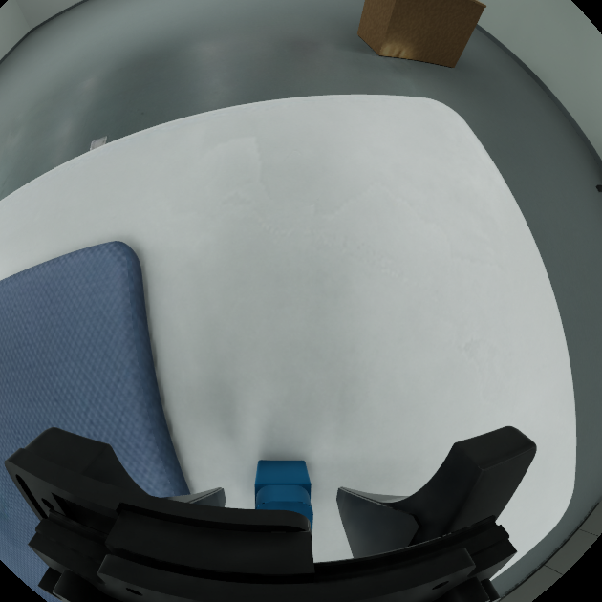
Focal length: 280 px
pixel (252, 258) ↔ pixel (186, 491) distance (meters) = 0.18
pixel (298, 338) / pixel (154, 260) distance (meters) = 0.13
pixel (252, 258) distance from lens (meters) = 0.20
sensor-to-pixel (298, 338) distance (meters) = 0.19
